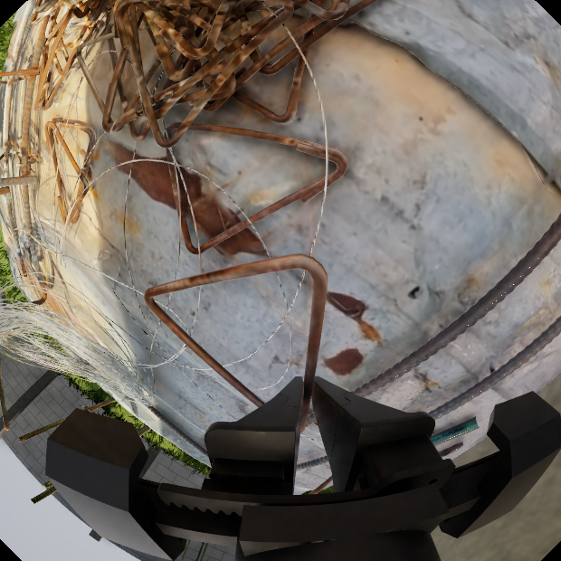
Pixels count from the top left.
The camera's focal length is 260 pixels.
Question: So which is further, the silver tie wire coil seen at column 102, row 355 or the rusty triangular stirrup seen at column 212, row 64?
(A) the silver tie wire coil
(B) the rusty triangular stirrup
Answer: (A)

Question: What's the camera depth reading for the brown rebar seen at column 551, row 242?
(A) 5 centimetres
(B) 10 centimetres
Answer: (B)

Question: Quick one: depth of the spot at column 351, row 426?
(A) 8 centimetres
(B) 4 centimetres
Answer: (A)

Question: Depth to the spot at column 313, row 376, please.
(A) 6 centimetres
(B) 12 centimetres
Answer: (B)

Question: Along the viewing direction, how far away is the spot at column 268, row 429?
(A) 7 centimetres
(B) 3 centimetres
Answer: (A)

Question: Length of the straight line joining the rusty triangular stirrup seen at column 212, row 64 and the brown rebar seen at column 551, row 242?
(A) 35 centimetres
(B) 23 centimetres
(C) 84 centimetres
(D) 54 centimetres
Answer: (B)

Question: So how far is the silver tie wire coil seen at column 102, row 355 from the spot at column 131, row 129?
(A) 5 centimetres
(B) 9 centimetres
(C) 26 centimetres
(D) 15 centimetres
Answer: (C)

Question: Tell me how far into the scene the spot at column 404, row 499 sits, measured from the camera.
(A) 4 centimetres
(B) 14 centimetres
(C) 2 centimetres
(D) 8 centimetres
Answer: (A)

